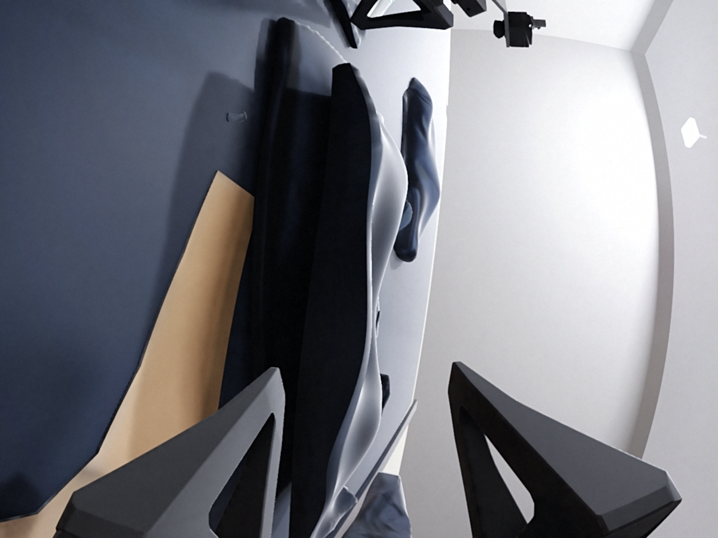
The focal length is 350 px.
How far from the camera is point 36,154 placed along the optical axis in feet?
0.215

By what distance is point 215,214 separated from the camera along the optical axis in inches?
5.83

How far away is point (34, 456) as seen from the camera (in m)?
0.065

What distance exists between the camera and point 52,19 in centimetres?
5.5

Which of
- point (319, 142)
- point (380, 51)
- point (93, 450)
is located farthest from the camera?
point (380, 51)

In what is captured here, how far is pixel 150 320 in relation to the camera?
0.389ft

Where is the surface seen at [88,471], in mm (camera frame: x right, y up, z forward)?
(-98, -73, 84)

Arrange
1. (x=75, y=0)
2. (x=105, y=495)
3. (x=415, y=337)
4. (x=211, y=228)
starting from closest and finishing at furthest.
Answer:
(x=105, y=495) < (x=75, y=0) < (x=211, y=228) < (x=415, y=337)

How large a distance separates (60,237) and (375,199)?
151 mm

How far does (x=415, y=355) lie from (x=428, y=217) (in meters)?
0.514

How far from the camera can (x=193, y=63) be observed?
0.386 feet

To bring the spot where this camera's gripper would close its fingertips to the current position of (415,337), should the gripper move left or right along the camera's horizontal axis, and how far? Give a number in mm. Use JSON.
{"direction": "right", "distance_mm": 147}

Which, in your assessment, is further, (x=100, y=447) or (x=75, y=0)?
(x=100, y=447)

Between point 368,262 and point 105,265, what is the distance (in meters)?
0.115

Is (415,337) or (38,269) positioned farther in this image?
(415,337)

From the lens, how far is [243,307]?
7.07 inches

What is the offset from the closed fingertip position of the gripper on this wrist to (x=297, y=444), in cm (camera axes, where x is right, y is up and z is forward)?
(-3.4, -5.4, 5.3)

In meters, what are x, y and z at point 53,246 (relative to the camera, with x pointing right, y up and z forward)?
(-0.092, 0.007, 0.076)

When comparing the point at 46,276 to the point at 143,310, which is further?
the point at 143,310

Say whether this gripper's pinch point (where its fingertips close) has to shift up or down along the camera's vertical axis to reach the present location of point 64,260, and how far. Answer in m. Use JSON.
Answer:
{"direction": "up", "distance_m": 0.039}

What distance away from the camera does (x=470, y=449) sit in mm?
88

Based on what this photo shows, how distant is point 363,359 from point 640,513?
0.136 m

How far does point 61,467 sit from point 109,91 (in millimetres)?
129

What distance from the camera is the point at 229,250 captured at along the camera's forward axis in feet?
0.530

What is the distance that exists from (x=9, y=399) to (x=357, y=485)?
0.536 m

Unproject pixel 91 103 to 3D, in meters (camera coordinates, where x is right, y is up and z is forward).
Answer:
(-0.086, 0.053, 0.079)

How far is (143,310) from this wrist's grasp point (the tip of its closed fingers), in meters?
0.087
